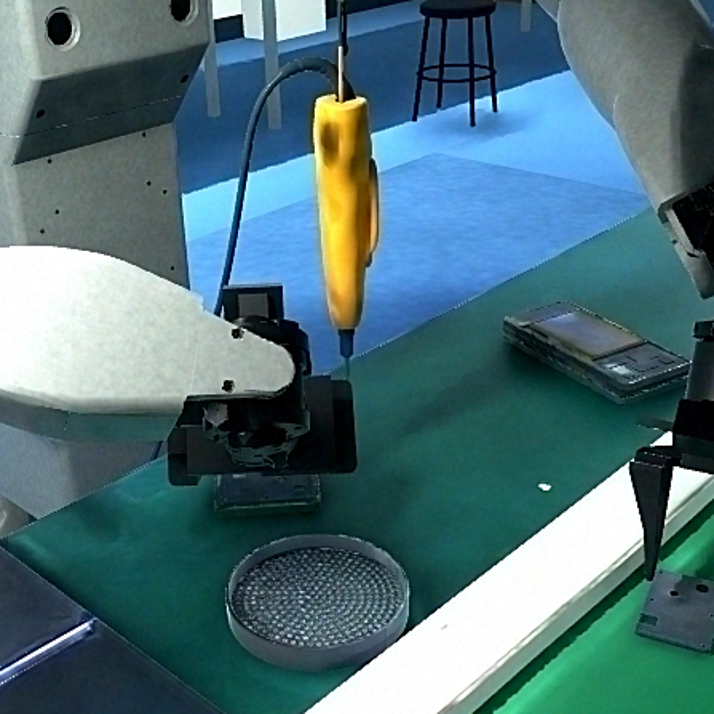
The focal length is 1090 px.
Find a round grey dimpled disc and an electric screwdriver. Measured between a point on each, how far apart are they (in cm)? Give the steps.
Round grey dimpled disc: at (366, 620), depth ≈ 69.1 cm
Electric screwdriver: at (347, 165), depth ≈ 75.1 cm
Offset in the image plane ≈ 29.9 cm
Depth offset = 75.1 - 69.1 = 6.0 cm
Distance = √(offset in the image plane² + depth offset²) = √(29.9² + 6.0²) = 30.5 cm
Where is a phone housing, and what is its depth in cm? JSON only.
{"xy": [628, 353], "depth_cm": 97.7}
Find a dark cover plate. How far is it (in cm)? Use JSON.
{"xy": [690, 607], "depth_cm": 69.9}
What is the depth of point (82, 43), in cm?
84.3
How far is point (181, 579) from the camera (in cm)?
75.5
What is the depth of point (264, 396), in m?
0.60
